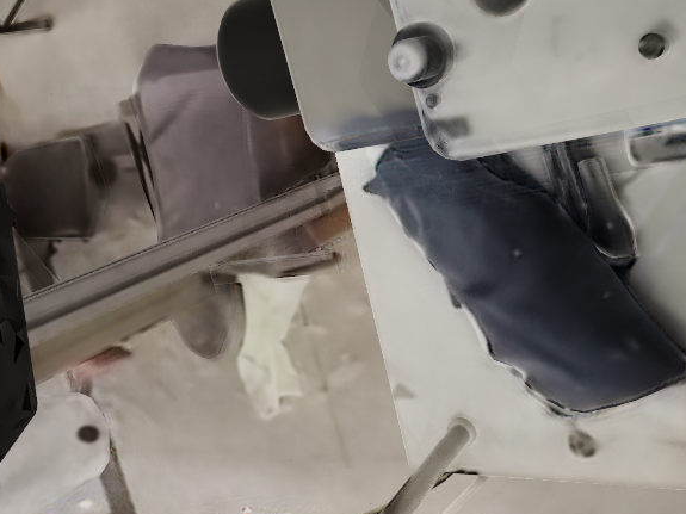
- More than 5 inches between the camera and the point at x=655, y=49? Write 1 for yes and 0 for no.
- 1
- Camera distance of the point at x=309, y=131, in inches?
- Around 17.7 inches.
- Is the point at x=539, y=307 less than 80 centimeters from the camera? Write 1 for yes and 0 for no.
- 1
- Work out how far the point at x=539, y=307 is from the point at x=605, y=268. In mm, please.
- The distance is about 48 millimeters.
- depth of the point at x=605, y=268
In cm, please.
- Close to 54.5 centimeters.
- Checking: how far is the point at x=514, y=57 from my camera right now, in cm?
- Roughly 34.5 centimeters from the viewpoint.
